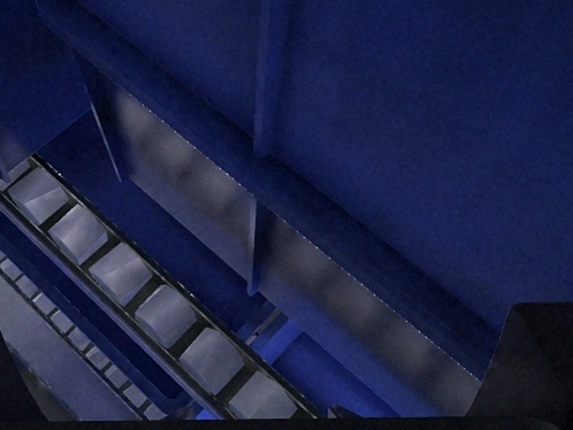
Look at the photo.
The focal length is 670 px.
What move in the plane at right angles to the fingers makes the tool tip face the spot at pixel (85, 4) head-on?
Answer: left by 7.0 cm, up by 5.4 cm
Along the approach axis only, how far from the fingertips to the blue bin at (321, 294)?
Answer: 13.5 cm
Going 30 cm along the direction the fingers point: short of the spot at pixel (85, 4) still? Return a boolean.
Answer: false
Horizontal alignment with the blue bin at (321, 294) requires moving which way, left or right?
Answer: right
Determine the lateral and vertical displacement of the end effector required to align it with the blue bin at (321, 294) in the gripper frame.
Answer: right by 3.1 cm, down by 7.3 cm
